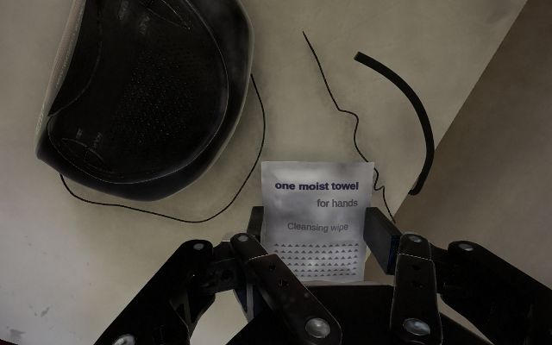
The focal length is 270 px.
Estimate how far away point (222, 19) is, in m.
0.126
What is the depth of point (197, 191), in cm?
19.9
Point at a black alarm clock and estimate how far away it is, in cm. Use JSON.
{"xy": [122, 74], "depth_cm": 12.8}
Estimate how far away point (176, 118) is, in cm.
13.5
